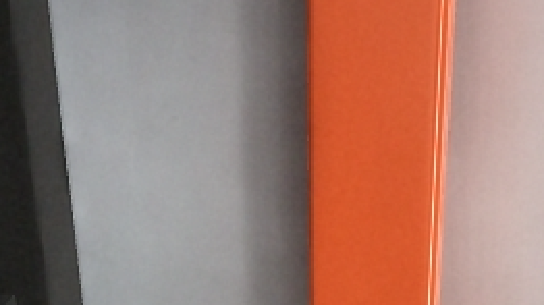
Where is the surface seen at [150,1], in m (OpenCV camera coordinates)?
(-0.019, -0.024, 0.211)

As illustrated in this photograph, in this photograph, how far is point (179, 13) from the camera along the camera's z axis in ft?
0.69

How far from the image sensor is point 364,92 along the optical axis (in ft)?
0.60

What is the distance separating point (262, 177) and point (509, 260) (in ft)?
0.15

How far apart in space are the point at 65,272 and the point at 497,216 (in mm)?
152

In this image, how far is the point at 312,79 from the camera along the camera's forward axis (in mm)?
181

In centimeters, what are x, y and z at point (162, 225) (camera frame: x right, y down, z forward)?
(-1.9, 1.3, 23.0)

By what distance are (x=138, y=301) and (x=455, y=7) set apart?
82 mm

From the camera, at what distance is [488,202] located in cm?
21.7

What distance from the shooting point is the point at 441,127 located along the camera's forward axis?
0.611 ft

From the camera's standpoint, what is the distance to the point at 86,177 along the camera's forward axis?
0.23m

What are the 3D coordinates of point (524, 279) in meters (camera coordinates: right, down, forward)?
(0.044, 0.022, 0.222)

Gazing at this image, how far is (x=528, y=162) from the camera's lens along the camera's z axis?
8.34 inches

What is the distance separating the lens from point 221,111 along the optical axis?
21.8 centimetres

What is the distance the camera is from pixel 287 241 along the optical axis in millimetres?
227

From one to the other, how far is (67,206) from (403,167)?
0.16m
